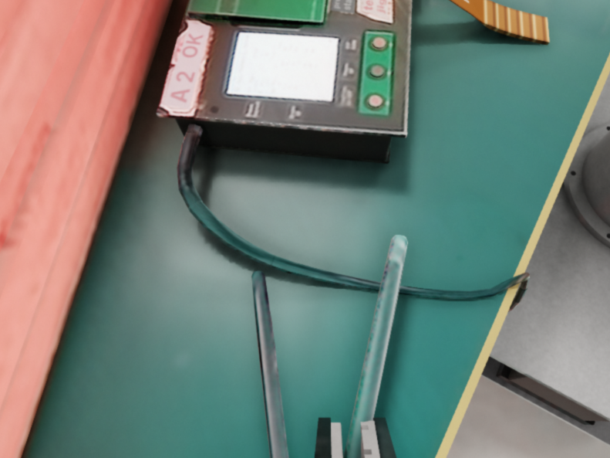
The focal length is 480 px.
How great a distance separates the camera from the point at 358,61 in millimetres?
190

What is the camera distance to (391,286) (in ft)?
0.494

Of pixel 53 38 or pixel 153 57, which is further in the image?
pixel 153 57

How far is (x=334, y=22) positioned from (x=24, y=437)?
19.4 cm

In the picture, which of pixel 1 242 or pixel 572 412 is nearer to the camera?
pixel 1 242

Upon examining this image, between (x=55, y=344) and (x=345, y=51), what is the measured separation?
0.158 metres

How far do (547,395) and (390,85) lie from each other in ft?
1.821

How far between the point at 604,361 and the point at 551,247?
140mm

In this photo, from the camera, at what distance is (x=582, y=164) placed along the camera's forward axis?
605 millimetres

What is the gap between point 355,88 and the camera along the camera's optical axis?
185 mm

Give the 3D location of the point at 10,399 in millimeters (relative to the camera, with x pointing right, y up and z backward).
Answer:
(-96, -56, -162)

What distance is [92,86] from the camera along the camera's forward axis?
187 mm

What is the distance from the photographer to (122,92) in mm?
207

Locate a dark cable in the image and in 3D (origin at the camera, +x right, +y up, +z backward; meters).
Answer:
(229, 240), at (-0.028, -0.004, -0.182)

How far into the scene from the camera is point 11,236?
15.9cm

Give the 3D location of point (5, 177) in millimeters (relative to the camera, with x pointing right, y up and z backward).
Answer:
(-94, 16, -155)

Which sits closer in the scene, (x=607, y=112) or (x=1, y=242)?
(x=1, y=242)

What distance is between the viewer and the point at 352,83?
186 mm
